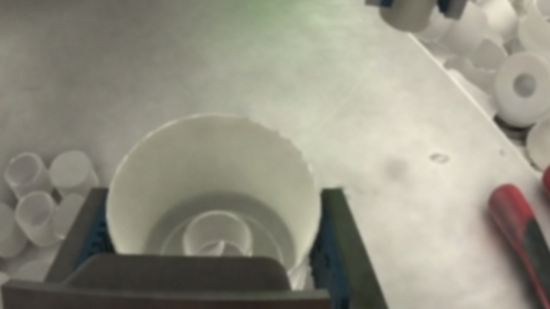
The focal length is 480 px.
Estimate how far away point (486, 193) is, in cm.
21.3
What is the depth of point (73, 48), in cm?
27.6
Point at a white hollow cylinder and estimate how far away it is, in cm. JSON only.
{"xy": [203, 193], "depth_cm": 17.1}
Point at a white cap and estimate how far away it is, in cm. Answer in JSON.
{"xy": [534, 68], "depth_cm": 32.2}
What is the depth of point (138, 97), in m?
0.252
